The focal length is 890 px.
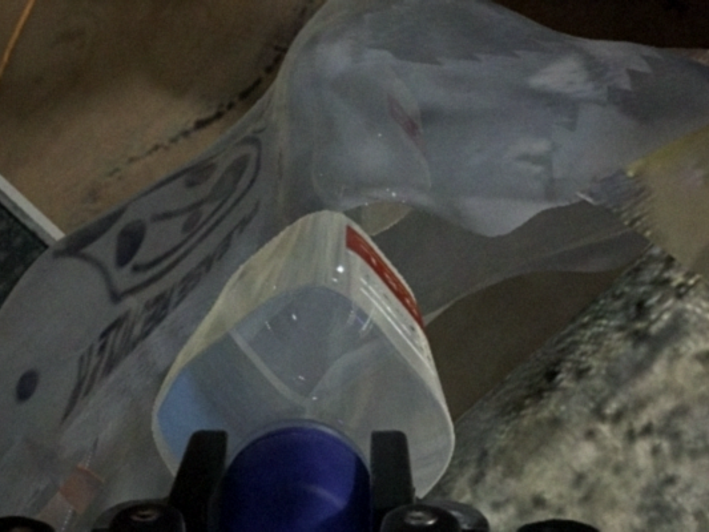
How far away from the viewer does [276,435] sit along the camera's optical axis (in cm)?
17.4

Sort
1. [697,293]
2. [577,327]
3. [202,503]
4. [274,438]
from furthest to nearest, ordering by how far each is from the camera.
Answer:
[577,327]
[697,293]
[274,438]
[202,503]

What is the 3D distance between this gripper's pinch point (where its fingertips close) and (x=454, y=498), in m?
0.07

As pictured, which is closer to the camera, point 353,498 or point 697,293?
point 353,498

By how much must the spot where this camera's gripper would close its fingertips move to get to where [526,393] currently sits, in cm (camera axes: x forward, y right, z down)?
(6.1, 5.9, -0.9)

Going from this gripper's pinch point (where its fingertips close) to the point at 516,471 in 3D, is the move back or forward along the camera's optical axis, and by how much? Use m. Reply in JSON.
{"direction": "forward", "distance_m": 0.048}

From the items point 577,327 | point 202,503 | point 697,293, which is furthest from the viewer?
point 577,327

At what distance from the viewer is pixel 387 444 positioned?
0.561 feet

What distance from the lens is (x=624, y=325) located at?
0.23 meters

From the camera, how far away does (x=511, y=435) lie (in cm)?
23.5

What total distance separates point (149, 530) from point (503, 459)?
123 mm

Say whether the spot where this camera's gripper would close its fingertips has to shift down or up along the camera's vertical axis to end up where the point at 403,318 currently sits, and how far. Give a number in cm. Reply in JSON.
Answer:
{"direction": "up", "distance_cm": 2.9}

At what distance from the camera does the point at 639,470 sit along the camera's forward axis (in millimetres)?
234

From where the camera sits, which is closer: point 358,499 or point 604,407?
point 358,499

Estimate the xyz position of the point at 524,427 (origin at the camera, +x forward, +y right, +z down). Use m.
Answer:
(0.233, 0.044, 0.042)

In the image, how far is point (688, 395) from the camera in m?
0.23

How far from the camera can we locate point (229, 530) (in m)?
0.16

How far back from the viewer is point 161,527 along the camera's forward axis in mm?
131

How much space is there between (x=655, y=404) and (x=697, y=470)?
23mm

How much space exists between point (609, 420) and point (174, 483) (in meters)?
0.12

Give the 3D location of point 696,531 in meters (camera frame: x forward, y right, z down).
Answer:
(0.241, 0.091, 0.071)

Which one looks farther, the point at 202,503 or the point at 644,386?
the point at 644,386

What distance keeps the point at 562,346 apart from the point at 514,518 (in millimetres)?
48

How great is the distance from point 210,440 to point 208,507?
27mm

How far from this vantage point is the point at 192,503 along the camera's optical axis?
0.15 m

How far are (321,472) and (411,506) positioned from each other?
0.082ft

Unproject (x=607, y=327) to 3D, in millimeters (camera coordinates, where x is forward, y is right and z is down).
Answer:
(238, 67, 16)
